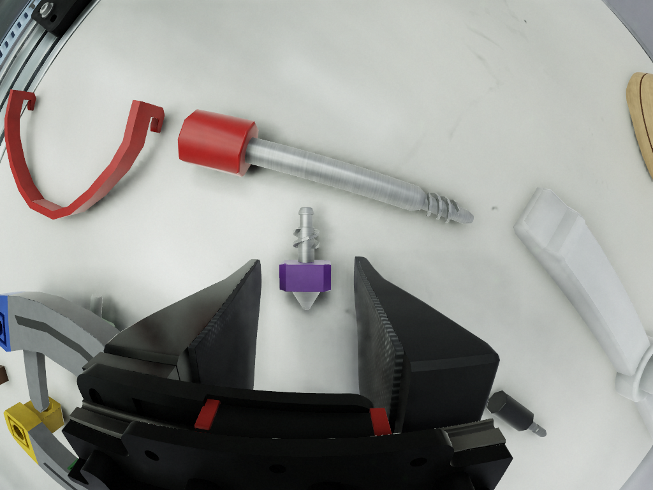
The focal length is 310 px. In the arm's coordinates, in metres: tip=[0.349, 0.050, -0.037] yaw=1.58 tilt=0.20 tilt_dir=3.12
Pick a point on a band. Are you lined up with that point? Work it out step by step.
Band: at (12, 140)
Where the gripper would land: (312, 288)
Offset right in the picture ≈ -0.208 m
Offset up in the picture ≈ 0.092 m
Picture right, in the arm's axes = (cos(yaw), sin(yaw)) = (cos(1.58), sin(1.58)) = (-0.009, 1.000)
Picture up, in the arm's axes = (-sin(yaw), cos(yaw)) = (-1.000, -0.009)
Move = offset right · picture right + offset up · picture up = -0.208 · (-0.009, 1.000) + 0.092 · (-1.000, -0.009) = (-0.090, -0.209) m
Goal = tip + move = (0.349, 0.050) + (-0.090, -0.209) = (0.259, -0.159) m
Length of the move = √((-0.090)² + (-0.209)²) = 0.228 m
Lined up (within 0.02 m)? 0.228 ≥ 0.02, so no
